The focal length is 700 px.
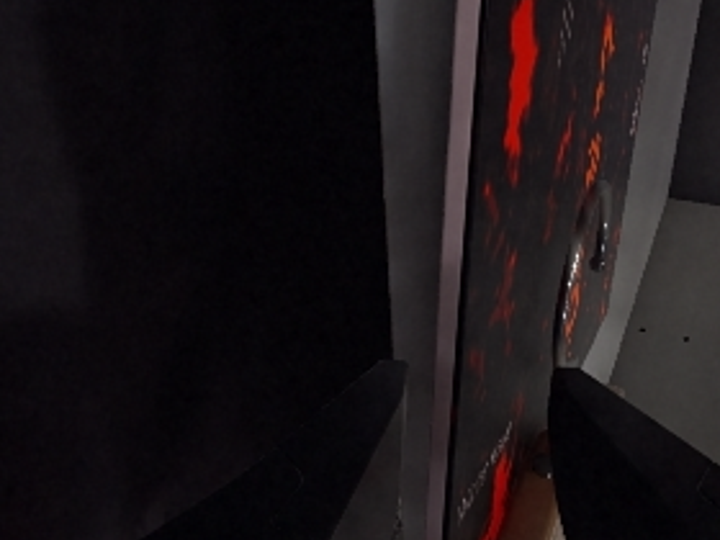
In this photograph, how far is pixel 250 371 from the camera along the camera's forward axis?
10.93 inches

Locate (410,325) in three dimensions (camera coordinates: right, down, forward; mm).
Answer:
(11, 11, 143)

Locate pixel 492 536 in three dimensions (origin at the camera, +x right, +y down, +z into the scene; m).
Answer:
(0.032, 0.063, 0.162)

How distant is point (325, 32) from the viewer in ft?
0.886

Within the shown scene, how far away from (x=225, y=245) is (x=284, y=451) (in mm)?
168

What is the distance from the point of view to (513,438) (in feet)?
0.530

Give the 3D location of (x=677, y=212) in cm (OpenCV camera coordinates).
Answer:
(31.9, -5.8, 65.4)

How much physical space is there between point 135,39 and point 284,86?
6.9cm

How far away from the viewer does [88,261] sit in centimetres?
19.3

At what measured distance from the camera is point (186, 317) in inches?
9.19

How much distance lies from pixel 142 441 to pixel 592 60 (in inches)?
6.60

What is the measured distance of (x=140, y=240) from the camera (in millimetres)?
207

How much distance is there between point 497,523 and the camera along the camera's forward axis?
0.164 m

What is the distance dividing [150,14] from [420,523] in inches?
5.82

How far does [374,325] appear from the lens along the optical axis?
0.372 m

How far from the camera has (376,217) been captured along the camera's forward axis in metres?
0.333
